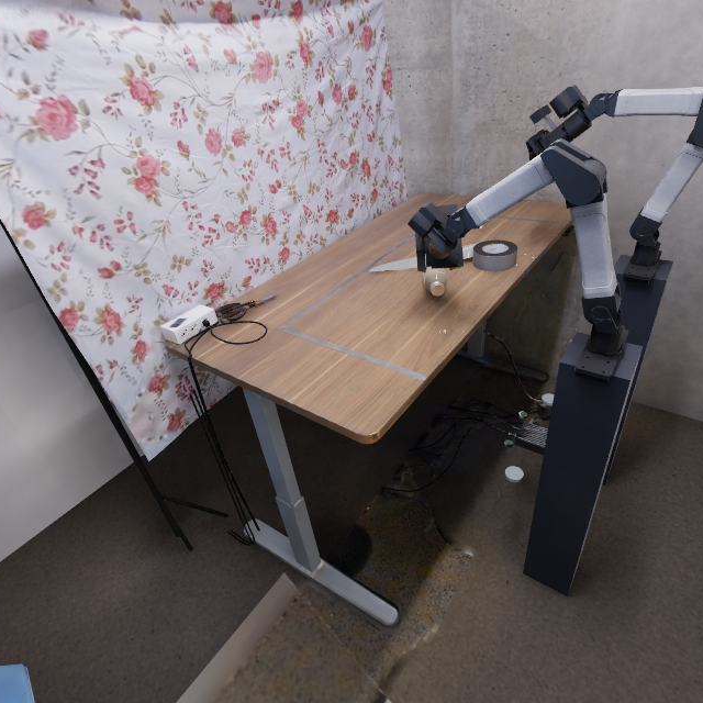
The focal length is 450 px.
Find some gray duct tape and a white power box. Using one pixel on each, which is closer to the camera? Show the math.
Gray duct tape: at (483, 255), depth ≈ 140.1 cm
White power box: at (180, 324), depth ≈ 125.4 cm
Depths: 125.4 < 140.1
Answer: white power box
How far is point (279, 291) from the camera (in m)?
1.47
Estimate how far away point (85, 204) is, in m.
1.03
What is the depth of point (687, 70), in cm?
144.0
